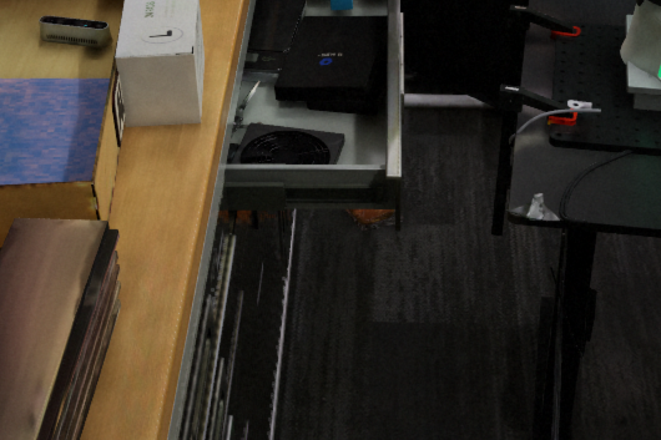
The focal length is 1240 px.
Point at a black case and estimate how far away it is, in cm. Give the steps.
Pixel: (321, 46)
Edge pixels: (285, 57), (381, 57)
Size in the image = 381 - 285 = 96 px
Actual size: about 13.1 cm
Depth = focal length * actual size / size in the image = 1240 * 13.1 / 96 = 169.2 cm
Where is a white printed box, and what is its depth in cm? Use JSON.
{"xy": [154, 50], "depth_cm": 131.6}
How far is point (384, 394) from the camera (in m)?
2.317
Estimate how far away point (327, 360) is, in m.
2.386
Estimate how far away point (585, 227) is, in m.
1.521
